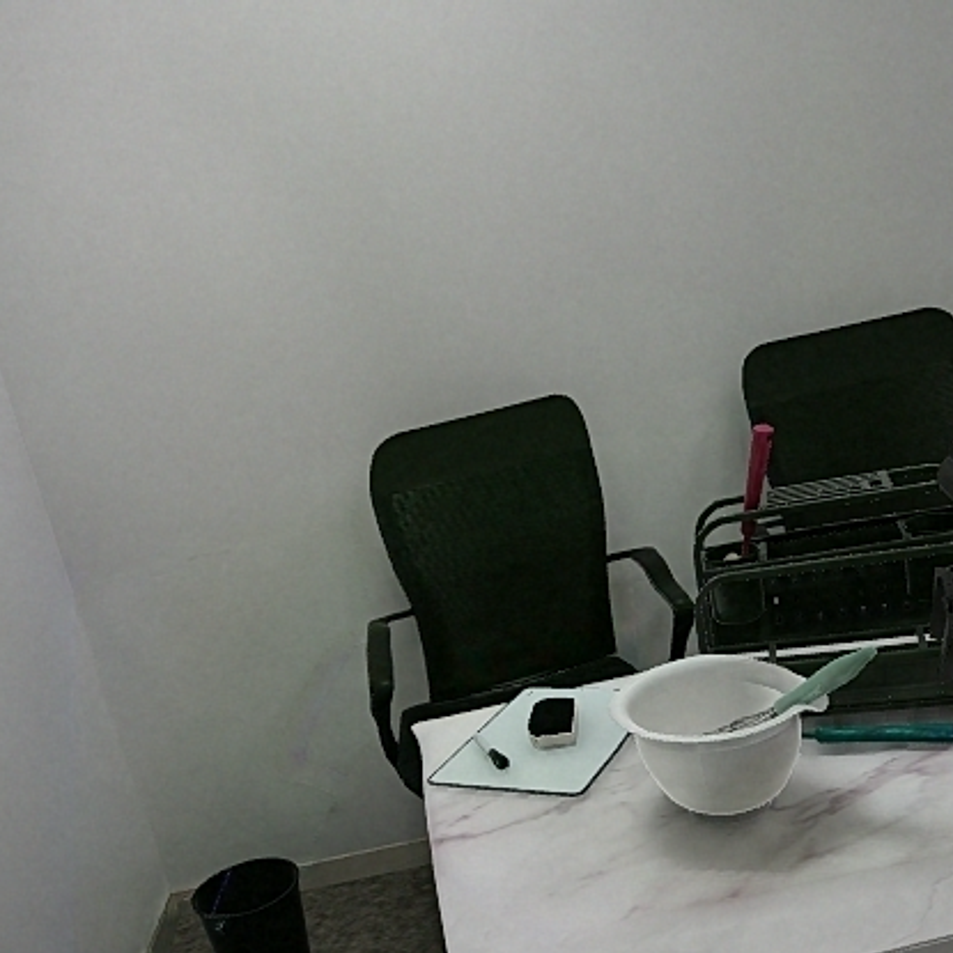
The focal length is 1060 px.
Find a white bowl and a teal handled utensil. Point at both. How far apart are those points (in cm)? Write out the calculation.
White bowl: at (756, 768), depth ~ 108.2 cm
Teal handled utensil: at (905, 733), depth ~ 120.8 cm
Gap in the image plane ~ 20.4 cm
Depth gap = 120.8 - 108.2 = 12.6 cm
Distance = sqrt(gap in the image plane**2 + depth gap**2) = sqrt(20.4**2 + 12.6**2) = 24.0 cm
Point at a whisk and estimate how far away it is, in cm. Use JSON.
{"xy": [809, 690], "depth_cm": 107.3}
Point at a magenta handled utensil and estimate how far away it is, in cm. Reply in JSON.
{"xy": [763, 439], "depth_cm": 127.9}
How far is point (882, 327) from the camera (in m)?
2.232
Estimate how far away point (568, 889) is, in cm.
108.8
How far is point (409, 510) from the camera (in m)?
2.233
